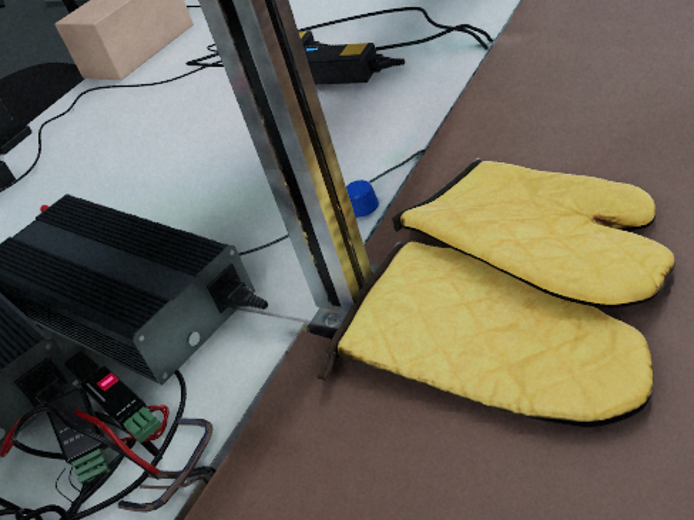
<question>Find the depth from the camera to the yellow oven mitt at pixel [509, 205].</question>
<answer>646 millimeters.</answer>
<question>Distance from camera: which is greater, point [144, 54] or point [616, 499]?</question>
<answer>Point [144, 54].</answer>
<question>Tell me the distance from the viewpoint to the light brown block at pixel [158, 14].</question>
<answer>1186 millimeters.</answer>
